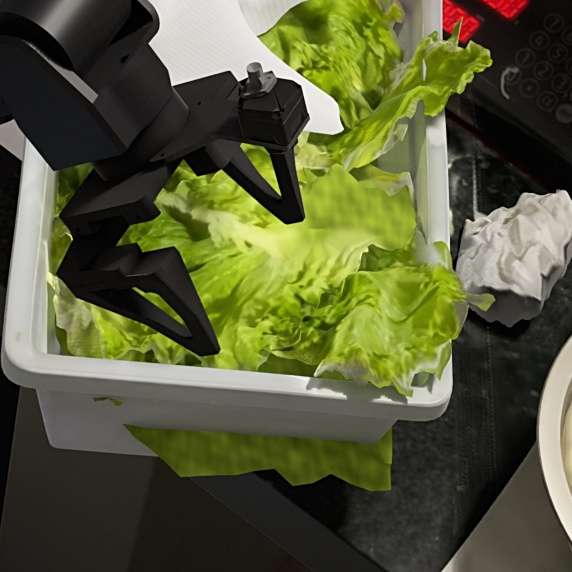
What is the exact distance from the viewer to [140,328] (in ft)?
4.629

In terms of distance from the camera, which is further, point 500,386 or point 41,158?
point 500,386

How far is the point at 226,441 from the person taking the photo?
1.441 meters

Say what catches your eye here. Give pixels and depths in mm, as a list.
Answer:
- lettuce leaf [442, 54]: 1534 mm

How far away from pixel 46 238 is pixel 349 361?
0.225m

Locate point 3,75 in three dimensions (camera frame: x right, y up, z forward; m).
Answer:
(-0.138, 0.103, 1.072)

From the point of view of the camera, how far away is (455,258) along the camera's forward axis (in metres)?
1.636

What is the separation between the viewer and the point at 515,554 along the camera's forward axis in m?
1.488

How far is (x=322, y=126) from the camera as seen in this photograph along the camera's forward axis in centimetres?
131.5

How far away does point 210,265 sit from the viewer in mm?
1431

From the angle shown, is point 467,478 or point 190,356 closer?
point 190,356

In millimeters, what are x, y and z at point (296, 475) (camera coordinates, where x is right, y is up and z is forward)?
(7, -124, 1436)

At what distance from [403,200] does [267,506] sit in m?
0.234

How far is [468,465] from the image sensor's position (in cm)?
153.4

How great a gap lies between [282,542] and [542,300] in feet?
0.840

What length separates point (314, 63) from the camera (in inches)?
60.96

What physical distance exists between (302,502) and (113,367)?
0.210 m
